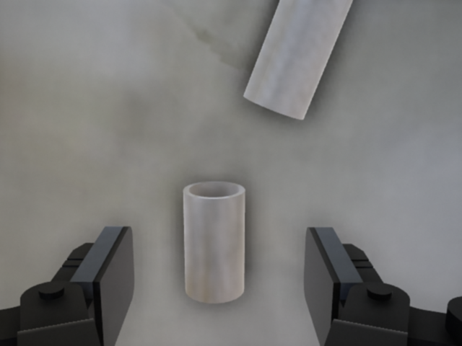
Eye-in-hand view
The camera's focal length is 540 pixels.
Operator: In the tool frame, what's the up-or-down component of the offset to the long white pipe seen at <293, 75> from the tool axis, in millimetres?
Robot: 51 up
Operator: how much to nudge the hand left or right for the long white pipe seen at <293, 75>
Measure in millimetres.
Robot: 21 to the right
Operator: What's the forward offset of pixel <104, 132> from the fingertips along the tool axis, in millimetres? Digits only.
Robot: 30
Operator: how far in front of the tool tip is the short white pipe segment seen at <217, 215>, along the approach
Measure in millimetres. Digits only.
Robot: 12
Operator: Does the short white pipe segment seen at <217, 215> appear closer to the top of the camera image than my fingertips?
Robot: yes
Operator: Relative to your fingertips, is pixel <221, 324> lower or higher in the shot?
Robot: lower
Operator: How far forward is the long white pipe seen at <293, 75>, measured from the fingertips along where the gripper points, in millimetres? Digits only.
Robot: 11
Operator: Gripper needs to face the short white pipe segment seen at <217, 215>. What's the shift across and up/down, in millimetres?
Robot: 0 to the left, then 10 up
